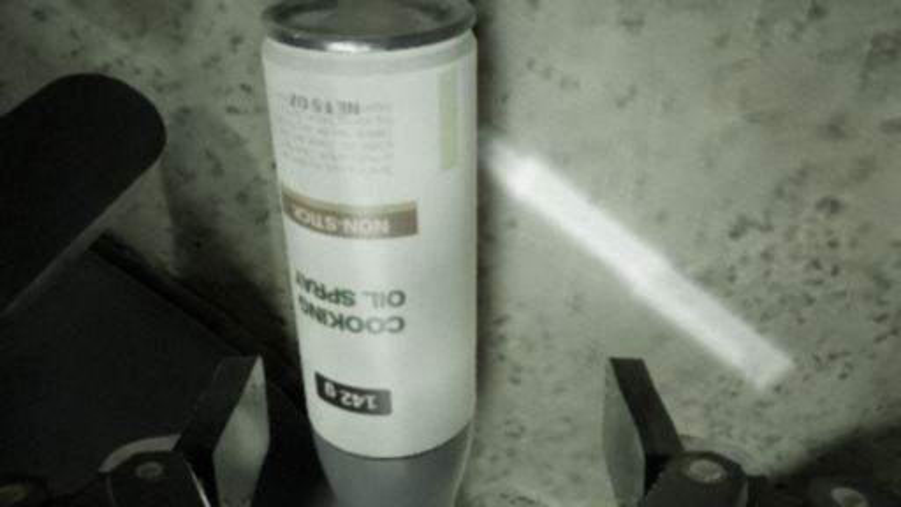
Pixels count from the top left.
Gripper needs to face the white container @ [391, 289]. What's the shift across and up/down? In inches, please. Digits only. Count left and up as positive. [+0.5, +0.3]
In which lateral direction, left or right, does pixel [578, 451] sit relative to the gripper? right
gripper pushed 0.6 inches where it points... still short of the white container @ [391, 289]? Yes
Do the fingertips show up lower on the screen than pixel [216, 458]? No
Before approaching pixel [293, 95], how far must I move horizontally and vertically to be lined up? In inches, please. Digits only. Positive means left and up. [+1.3, +2.2]
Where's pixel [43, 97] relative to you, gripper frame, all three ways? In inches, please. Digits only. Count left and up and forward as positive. [+3.8, +2.1, +1.8]
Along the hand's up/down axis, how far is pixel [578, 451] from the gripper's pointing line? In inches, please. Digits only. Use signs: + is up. -3.0
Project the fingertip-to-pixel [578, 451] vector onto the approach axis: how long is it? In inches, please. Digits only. 3.7
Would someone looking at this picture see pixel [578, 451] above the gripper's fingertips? No
